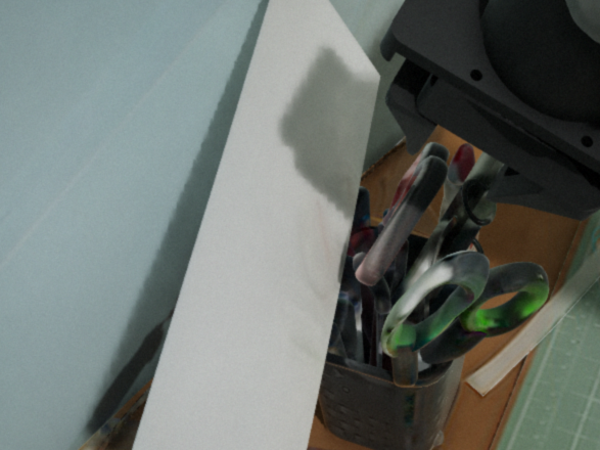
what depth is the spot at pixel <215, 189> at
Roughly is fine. The depth of the spot at pixel <215, 189> is 16 inches.
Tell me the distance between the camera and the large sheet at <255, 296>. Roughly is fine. The large sheet at <255, 296> sits 17 inches from the camera.
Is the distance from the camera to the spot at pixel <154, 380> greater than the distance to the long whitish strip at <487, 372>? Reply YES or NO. NO.
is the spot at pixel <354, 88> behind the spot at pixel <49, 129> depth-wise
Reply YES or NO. YES.
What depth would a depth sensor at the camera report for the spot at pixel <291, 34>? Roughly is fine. The spot at pixel <291, 34> is at a depth of 20 inches.
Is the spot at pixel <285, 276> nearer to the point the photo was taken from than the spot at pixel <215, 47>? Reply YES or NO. YES.
